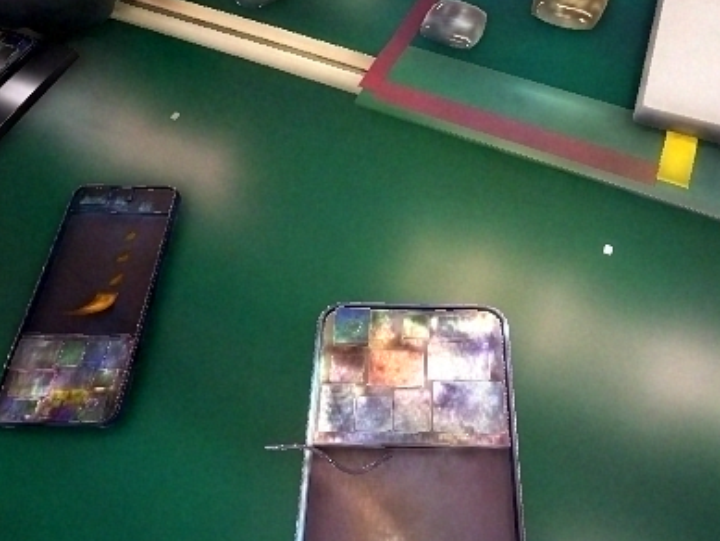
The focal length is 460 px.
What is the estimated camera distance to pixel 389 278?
306mm

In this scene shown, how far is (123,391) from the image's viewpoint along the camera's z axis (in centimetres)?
28.2

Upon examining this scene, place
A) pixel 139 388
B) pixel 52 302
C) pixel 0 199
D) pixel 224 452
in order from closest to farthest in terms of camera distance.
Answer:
pixel 224 452
pixel 139 388
pixel 52 302
pixel 0 199

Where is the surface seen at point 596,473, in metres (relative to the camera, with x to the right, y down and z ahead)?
(0.133, 0.114, 0.232)

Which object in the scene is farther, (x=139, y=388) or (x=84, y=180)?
(x=84, y=180)

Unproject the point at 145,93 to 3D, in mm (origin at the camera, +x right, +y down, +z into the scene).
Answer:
(-171, -142, 415)

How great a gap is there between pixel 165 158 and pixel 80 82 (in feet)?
0.394

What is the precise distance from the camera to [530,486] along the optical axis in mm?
234

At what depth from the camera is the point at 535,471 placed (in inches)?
9.32

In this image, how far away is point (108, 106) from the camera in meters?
0.411

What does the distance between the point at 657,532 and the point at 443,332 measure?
0.175m

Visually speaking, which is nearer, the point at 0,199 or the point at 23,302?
the point at 23,302

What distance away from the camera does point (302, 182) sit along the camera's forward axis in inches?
13.91

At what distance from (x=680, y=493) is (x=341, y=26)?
44.2 cm

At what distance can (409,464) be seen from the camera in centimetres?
15.6

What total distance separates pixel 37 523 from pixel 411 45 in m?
0.426

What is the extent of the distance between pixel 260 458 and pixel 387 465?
0.128 metres

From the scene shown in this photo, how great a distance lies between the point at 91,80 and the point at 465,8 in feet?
1.066

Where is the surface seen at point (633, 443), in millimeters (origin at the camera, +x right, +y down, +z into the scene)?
(158, 100, 237)

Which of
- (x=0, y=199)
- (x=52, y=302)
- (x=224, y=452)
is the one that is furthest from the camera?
(x=0, y=199)

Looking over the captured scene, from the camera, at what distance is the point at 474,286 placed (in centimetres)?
29.6

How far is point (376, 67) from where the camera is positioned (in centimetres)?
39.9

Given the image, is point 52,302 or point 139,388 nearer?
point 139,388
